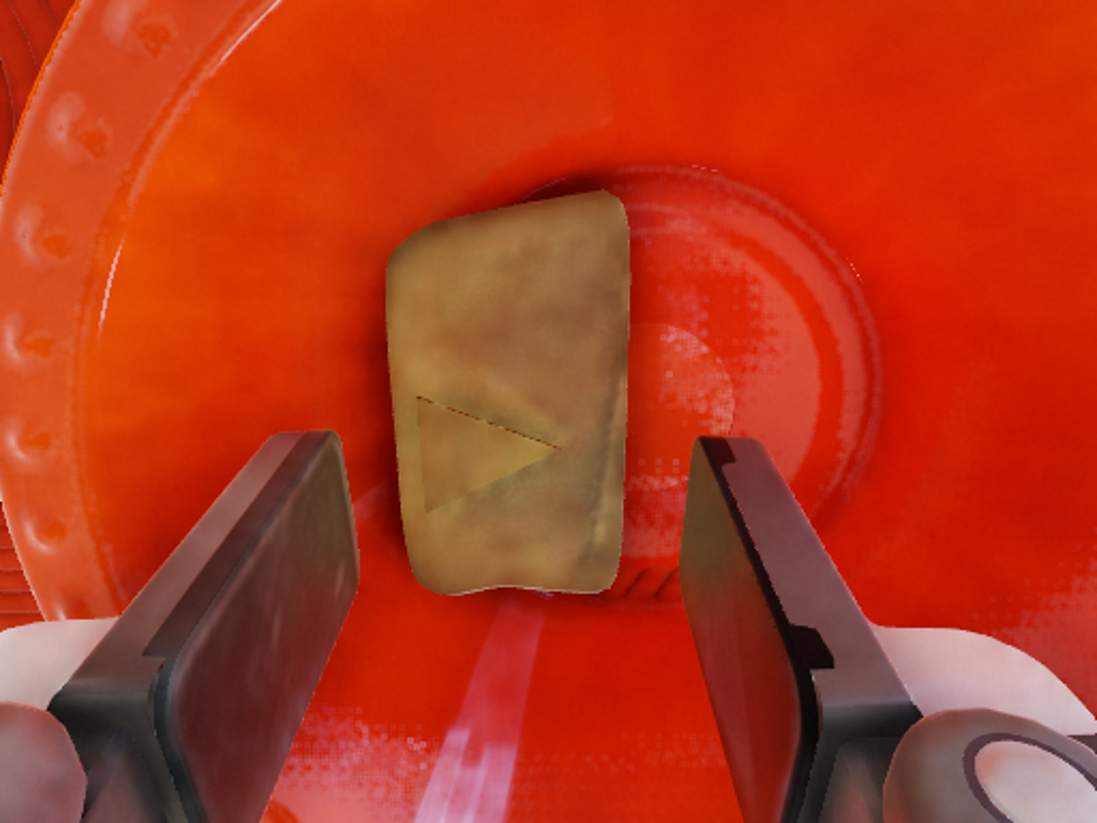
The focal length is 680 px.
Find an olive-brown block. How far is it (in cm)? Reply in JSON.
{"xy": [481, 313], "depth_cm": 9.9}
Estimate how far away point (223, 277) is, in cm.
7.3
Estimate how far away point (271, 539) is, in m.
0.056
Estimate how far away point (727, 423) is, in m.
0.113
